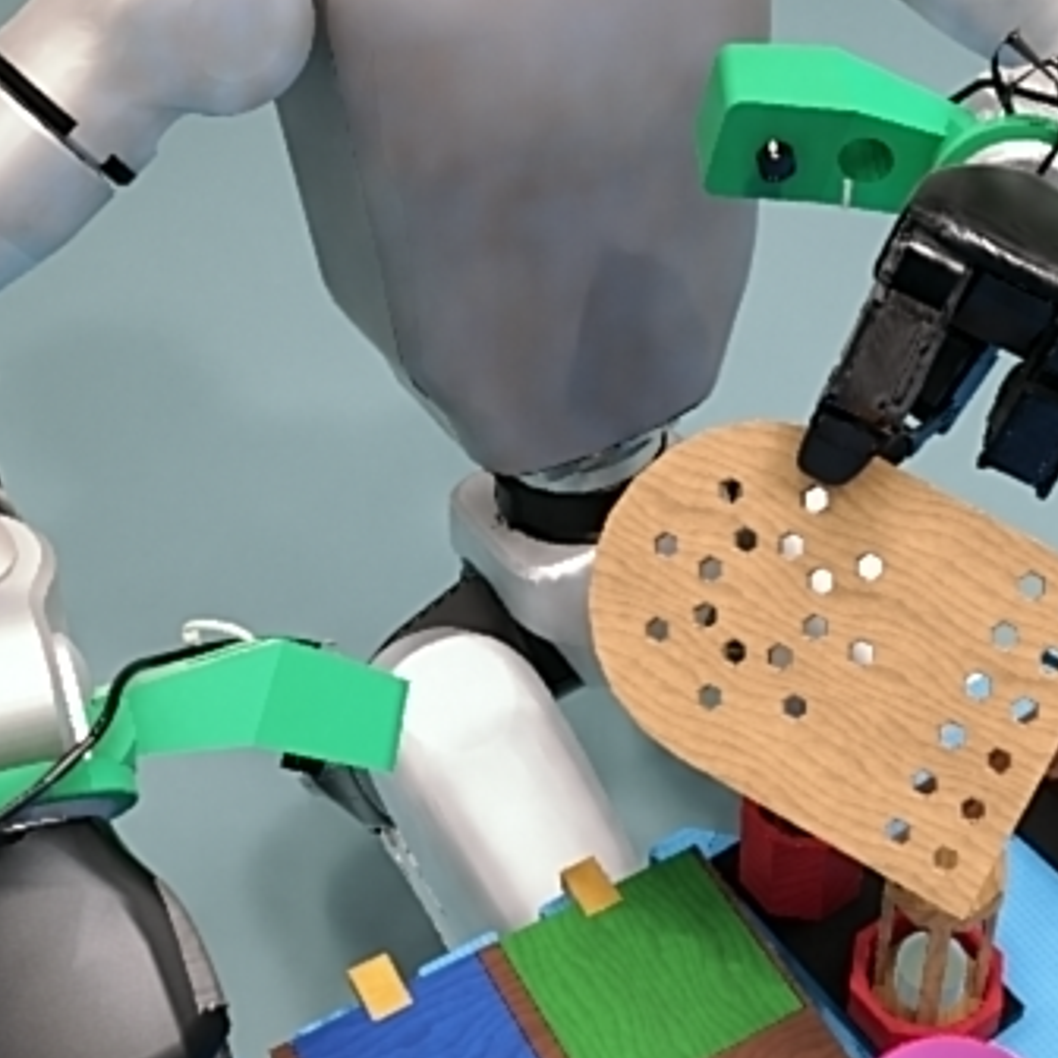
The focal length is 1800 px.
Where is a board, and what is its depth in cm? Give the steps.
Position in the image: (876, 766)
Opposite edges: (607, 517), (1051, 758)
Apparent size = √((1051 - 607)² + (758 - 517)²) = 505 px
Physical size ≈ 17.4 cm
Depth = focal length · physical size / apparent size = 1800 · 17.4 / 505 = 62.0 cm
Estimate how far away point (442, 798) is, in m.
0.863
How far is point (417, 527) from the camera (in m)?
1.466
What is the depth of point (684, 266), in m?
0.815
